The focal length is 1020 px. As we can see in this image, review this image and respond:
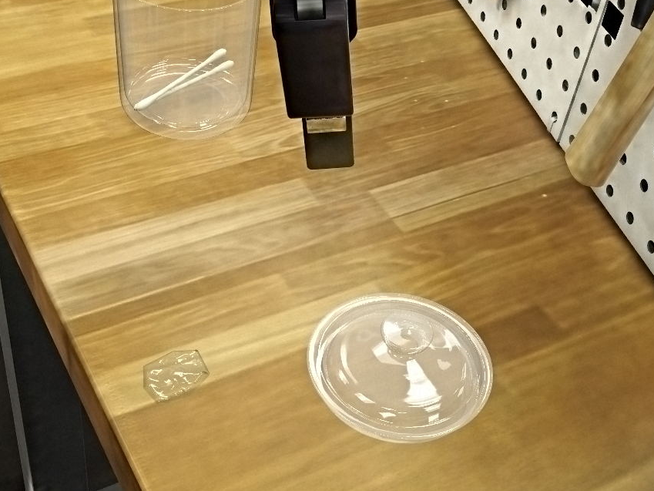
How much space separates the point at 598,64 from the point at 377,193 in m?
0.16

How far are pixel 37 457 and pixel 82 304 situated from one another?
19.55 inches

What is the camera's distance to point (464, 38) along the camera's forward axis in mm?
760

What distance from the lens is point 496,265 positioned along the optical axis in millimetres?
583

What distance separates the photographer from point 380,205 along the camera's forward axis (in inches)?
24.07

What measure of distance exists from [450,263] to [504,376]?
0.08 meters

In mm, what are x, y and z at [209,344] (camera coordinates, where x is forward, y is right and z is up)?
(520, -59, -50)

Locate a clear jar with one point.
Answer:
[209, 23]

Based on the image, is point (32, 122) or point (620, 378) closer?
point (620, 378)

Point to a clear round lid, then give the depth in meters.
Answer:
(430, 354), 0.503 meters

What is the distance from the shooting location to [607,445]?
1.636 feet

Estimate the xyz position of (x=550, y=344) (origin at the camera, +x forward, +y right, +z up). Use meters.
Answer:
(0.543, 0.119, -0.053)

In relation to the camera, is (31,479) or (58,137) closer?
(58,137)

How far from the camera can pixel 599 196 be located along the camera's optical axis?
2.068ft

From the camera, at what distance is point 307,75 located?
15.32 inches

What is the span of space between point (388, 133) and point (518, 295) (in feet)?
0.51

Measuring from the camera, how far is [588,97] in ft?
2.06

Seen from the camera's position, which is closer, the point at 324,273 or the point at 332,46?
the point at 332,46

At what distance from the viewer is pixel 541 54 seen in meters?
0.68
